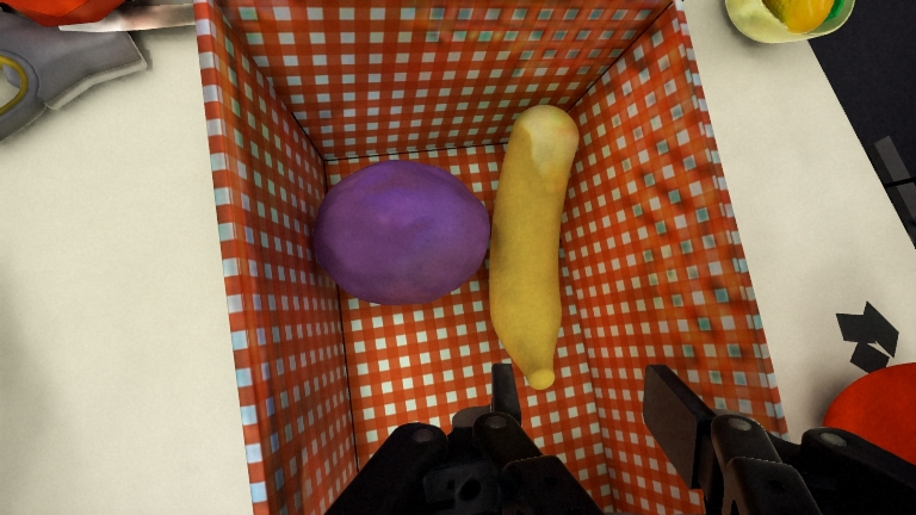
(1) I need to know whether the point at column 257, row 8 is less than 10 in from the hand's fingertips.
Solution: yes
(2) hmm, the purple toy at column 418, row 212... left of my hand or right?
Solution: left
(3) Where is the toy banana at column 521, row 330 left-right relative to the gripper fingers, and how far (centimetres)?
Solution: left by 1.4 cm
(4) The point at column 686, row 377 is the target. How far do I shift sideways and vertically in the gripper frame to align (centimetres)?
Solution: right by 5.5 cm / down by 1.2 cm
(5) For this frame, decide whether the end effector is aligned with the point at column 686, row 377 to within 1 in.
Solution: no
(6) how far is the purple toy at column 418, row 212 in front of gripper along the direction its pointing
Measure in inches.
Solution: about 1.2 in
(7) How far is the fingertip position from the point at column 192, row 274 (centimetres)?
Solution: about 18.2 cm
